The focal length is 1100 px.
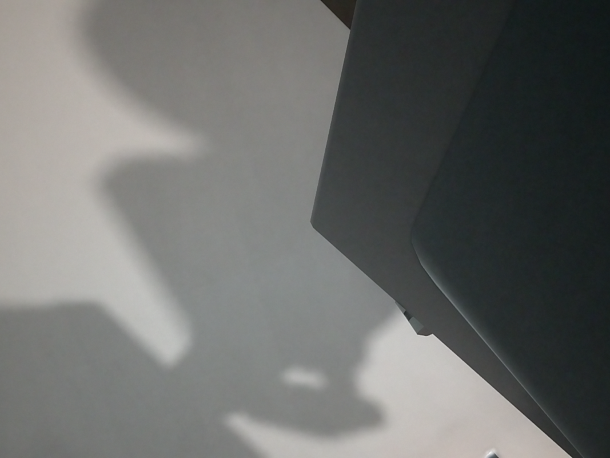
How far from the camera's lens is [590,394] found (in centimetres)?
25.9

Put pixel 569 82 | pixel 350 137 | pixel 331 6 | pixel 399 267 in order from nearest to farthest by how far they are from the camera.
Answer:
pixel 569 82 < pixel 350 137 < pixel 399 267 < pixel 331 6

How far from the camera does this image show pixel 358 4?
233mm

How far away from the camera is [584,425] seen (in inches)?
10.71

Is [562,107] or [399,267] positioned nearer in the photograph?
[562,107]

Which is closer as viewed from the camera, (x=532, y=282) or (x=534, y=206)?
(x=534, y=206)

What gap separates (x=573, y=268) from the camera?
9.02 inches

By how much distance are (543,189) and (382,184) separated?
0.246ft

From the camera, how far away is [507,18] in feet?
0.646

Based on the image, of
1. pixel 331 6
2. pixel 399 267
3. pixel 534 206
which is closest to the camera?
pixel 534 206

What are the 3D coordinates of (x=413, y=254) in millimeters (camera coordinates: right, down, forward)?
(31, 7, 309)

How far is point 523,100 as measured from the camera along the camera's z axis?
20.7 cm

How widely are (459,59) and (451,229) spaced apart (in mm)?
63

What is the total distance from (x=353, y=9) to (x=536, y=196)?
1.355 meters

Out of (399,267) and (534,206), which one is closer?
(534,206)

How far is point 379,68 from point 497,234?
0.046 metres

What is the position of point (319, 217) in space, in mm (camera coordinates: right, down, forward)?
(4, -4, 343)

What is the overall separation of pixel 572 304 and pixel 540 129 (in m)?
0.049

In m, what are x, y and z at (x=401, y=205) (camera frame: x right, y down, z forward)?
(0.026, -0.006, 0.291)

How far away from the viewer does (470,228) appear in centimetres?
26.2

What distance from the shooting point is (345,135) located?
0.285 m

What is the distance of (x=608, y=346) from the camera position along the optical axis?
236 mm

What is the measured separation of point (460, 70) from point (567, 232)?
0.129ft
